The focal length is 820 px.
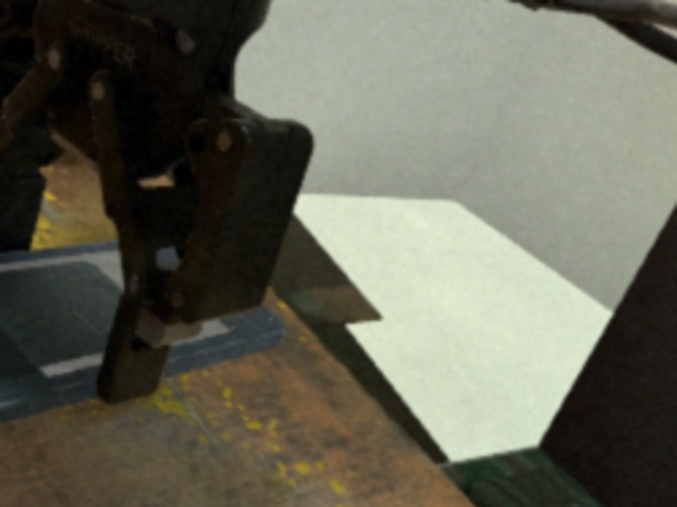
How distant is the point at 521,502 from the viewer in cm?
83.7

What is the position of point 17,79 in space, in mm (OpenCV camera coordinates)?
(-122, -66, 296)

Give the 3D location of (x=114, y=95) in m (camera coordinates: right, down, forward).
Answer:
(-0.065, -0.045, 0.227)

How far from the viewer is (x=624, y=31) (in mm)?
185

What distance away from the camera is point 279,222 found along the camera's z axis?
0.226 meters

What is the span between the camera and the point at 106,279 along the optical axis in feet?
1.014

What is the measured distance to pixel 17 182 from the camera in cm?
28.6

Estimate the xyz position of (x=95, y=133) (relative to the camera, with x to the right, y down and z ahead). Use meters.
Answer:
(-0.072, -0.035, 0.232)

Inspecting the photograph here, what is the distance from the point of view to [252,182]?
8.19 inches

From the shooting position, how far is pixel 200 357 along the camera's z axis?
0.288 metres

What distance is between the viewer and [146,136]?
0.749 feet

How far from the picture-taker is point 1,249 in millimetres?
297
